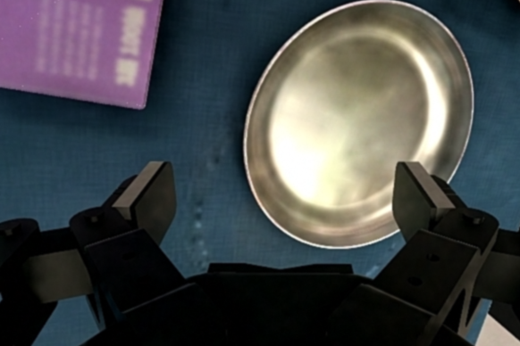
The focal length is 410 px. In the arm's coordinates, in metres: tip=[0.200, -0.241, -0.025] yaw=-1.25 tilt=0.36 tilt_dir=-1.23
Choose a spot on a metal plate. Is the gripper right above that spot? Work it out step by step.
Metal plate: pixel (391, 86)
Where the gripper would land: (246, 138)
Offset right in the picture ~ 0.087 m
Offset up in the picture ~ 0.018 m
Picture right, in the arm's axes = (cos(yaw), sin(yaw)) = (cos(-1.25), sin(-1.25)) = (0.315, -0.949)
Picture up, in the arm's axes = (-sin(yaw), cos(yaw)) = (0.949, 0.315)
Move = offset right * picture right + offset up * picture up = 0.087 * (0.315, -0.949) + 0.018 * (0.949, 0.315) = (0.044, -0.077) m
Target = tip + move = (0.200, -0.241) + (0.044, -0.077) = (0.244, -0.318) m
Length of the move = sqrt(0.044**2 + (-0.077)**2) = 0.089 m
Lined up (within 0.02 m)? 0.089 >= 0.02, so no
